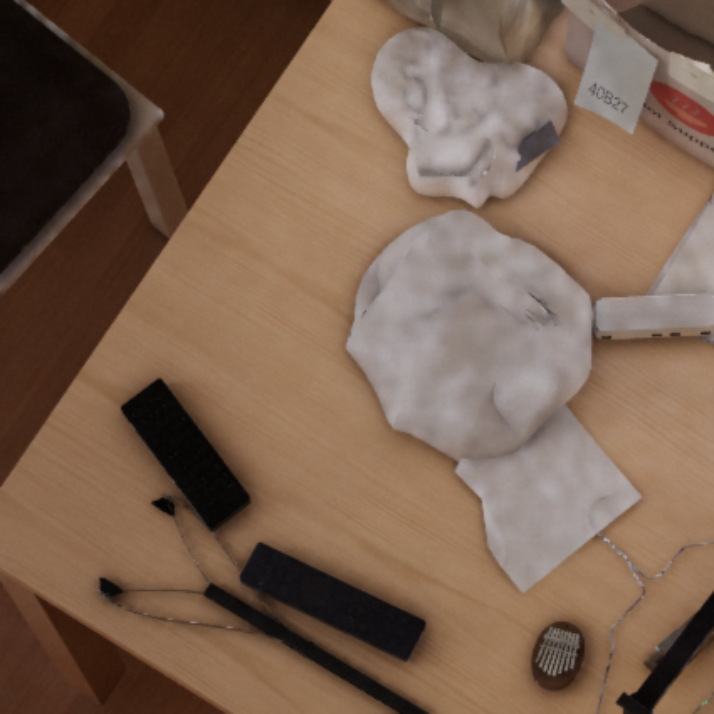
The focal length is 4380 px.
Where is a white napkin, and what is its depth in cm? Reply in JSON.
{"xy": [516, 493], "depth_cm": 455.1}
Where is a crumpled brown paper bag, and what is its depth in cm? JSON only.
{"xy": [484, 7], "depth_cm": 456.9}
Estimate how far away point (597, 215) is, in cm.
464.2
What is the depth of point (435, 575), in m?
4.529
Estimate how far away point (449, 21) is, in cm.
463.9
